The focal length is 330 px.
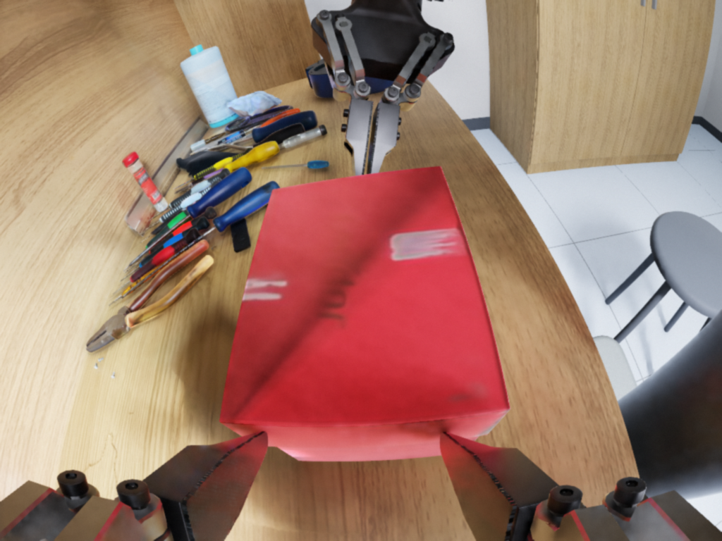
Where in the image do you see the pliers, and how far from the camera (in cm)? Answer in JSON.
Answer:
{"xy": [119, 325], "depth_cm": 26.1}

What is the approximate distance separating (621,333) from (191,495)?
0.97m

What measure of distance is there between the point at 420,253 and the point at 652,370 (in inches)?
45.32

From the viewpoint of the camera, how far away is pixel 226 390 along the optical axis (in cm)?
10.5

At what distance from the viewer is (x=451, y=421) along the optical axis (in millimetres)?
90

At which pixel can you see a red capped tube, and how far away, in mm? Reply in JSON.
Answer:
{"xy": [144, 184], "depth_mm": 365}

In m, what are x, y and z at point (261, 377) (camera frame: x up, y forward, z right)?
(-0.037, 0.107, -0.034)

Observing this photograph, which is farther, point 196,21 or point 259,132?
point 196,21

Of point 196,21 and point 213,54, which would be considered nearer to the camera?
point 213,54

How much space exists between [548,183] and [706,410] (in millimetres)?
1534

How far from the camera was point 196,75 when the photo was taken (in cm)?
48.3

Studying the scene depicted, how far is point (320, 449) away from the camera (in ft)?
0.44

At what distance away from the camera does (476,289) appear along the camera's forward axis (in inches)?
4.52

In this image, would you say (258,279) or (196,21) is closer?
(258,279)

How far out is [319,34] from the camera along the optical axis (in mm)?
165

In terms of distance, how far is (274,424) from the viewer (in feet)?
0.31

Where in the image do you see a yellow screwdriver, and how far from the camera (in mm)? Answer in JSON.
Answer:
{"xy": [271, 151], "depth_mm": 404}

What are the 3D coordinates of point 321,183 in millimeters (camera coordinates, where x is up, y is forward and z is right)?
(48, 175, -22)

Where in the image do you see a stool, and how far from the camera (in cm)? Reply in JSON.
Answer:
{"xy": [691, 277], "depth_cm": 44.6}

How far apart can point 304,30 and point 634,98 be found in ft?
5.10

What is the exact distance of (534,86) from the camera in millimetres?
1097
